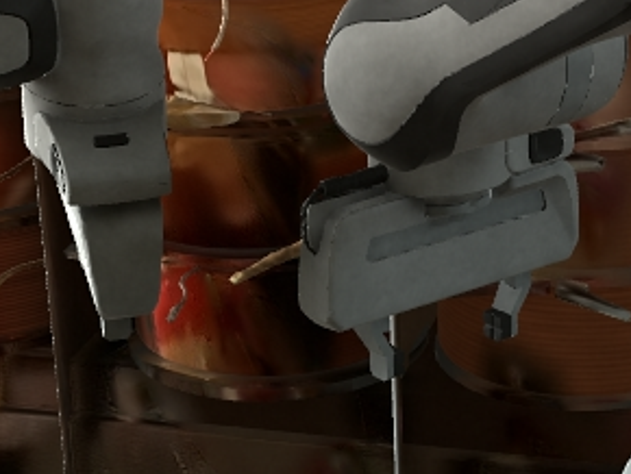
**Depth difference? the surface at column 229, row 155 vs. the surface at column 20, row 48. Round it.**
Estimated 0.3 m.

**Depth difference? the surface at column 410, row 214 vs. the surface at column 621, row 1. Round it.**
Estimated 0.3 m.

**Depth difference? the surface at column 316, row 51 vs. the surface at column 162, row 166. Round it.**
Estimated 0.3 m.

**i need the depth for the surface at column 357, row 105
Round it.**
1.1 m or so.

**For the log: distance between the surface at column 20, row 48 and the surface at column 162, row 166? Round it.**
Just about 0.1 m.

